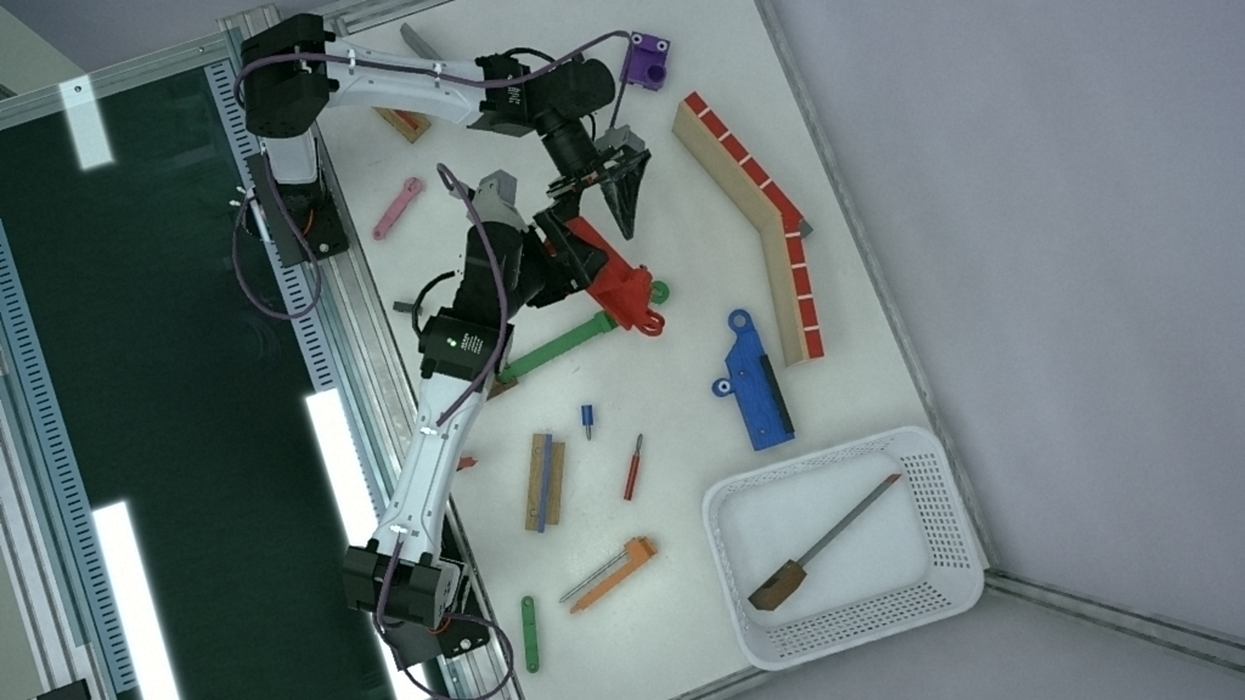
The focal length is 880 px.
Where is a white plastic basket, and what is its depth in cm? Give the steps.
Location: (874, 564)
Endpoints: (719, 583), (962, 507)
Span in pixels = √((962 - 719)² + (583 - 507)²) = 255 px
Real span ≈ 35.3 cm
Distance = focal length × real span / span in pixels = 880 × 35.3 / 255 = 121.8 cm
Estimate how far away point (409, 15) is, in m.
1.397
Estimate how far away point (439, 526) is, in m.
0.857
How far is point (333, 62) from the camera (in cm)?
91.2
